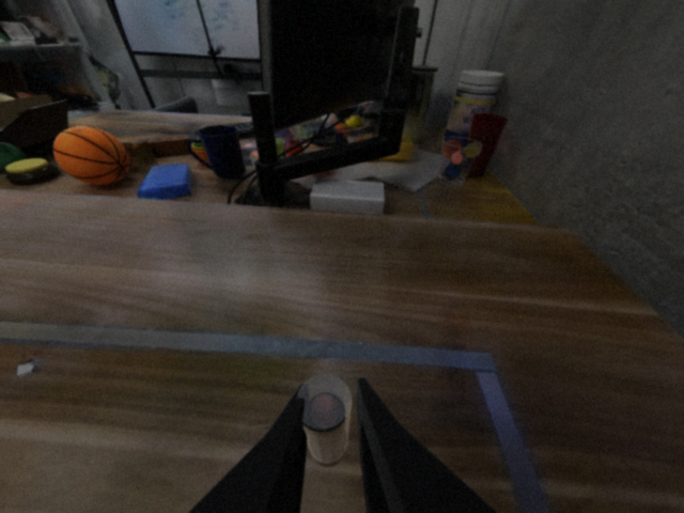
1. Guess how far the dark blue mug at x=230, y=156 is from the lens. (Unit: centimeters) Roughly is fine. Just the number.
57
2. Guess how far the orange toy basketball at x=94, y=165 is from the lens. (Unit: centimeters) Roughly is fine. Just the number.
51
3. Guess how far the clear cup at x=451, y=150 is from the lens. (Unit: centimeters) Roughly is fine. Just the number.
57
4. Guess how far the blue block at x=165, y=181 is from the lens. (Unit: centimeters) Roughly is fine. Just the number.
54
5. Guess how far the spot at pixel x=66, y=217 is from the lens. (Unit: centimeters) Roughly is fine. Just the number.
40
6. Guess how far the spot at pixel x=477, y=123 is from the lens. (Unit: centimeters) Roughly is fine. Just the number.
62
